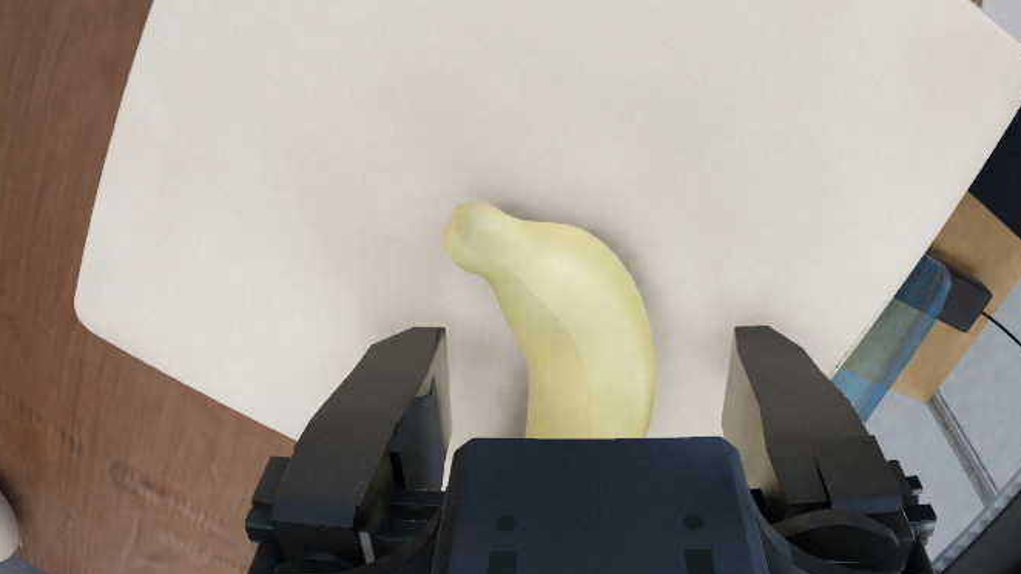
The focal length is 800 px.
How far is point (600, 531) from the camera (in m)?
0.064
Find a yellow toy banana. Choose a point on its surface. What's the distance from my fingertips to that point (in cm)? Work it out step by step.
Where the fingertips would meet: at (587, 374), depth ≈ 14.7 cm
Yellow toy banana: at (560, 267), depth ≈ 12.8 cm
Ahead = object depth - fingertip depth = 12.8 - 14.7 = -1.9 cm
Right of the fingertips ≈ -0.5 cm
Down from the fingertips ≈ -2.2 cm
Total distance = √(ahead² + right² + down²) = √((-1.9)² + (-0.5)² + (-2.2)²) = 2.9 cm
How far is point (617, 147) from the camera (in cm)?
13.9
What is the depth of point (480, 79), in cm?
13.5
